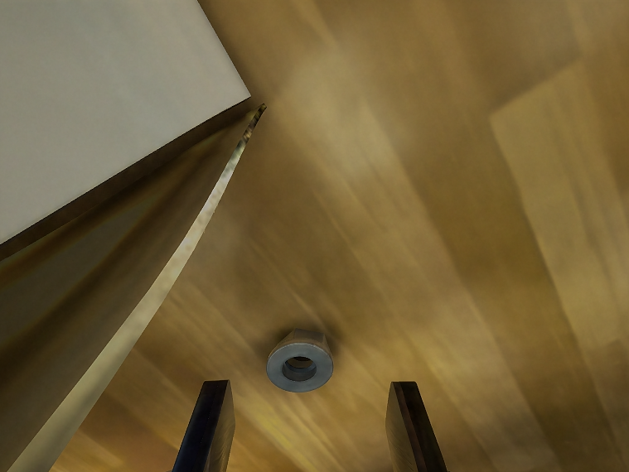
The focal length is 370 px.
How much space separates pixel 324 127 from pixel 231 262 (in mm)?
54

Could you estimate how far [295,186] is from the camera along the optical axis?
4.42 inches

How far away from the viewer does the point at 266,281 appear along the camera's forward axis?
0.127 meters

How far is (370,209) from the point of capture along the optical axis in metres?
0.116

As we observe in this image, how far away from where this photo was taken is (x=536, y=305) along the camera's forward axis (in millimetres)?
133

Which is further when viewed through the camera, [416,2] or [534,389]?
[534,389]

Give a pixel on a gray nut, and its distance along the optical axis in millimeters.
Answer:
(297, 341), 126 millimeters

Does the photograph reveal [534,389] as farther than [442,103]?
Yes

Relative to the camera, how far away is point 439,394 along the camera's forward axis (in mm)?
152

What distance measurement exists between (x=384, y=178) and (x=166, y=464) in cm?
16.5

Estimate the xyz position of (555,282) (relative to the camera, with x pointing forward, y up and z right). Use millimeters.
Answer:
(129, -16, 85)

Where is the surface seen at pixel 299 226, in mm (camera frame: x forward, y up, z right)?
(118, 3, -5)

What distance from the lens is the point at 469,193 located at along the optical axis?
114mm

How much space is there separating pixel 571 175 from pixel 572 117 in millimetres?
18

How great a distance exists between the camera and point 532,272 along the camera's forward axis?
0.416ft

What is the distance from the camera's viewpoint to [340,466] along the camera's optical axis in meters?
0.173

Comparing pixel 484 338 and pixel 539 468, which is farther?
pixel 539 468

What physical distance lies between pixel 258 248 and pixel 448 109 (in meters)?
0.072
